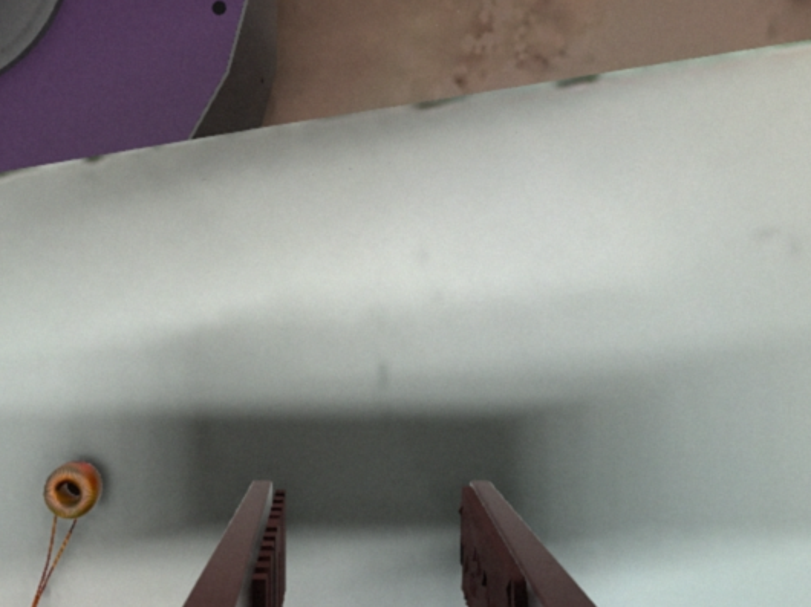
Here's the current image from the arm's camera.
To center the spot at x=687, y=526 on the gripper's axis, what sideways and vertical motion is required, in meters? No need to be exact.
Shift 0.08 meters right and 0.01 meters down.
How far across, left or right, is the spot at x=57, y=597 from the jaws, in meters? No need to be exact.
0.08 meters left.
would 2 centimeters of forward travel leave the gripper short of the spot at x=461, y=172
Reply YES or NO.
YES
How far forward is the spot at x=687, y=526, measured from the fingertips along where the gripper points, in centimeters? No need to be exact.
3 centimeters along the approach axis.
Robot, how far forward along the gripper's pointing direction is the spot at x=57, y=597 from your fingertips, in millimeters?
It's 34 millimeters.
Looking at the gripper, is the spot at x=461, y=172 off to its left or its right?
Should be right.
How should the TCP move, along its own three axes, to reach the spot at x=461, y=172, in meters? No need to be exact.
Go 0.02 meters right, 0.08 meters up and 0.03 meters forward.
